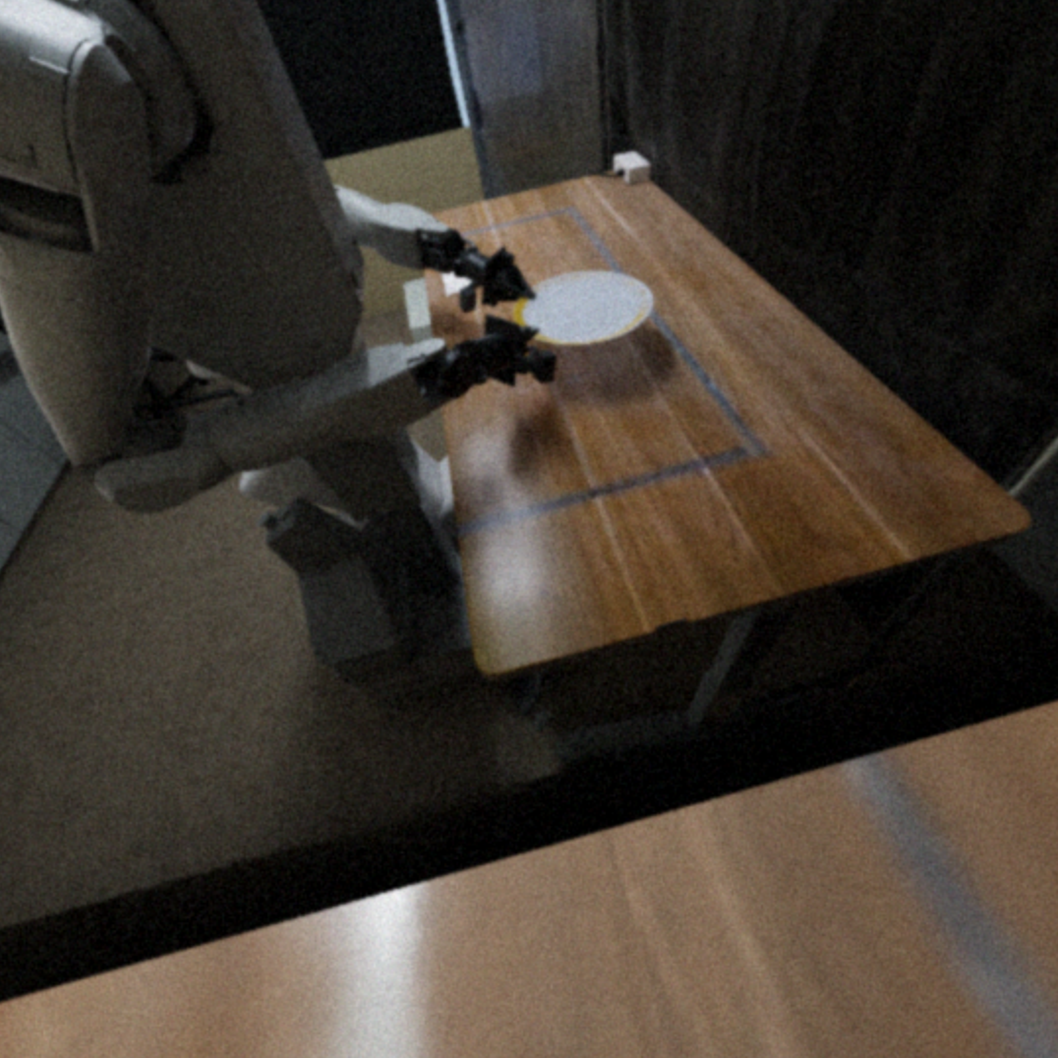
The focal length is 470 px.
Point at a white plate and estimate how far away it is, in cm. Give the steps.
Pixel: (624, 309)
Edge pixels: (513, 308), (652, 308)
Apparent size = 652 - 513 = 139 px
Real size: about 26.1 cm
Distance from the camera = focal length * real size / apparent size = 470 * 26.1 / 139 = 88.3 cm
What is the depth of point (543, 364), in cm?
70.5
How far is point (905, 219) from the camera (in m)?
0.712
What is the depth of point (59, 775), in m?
1.422
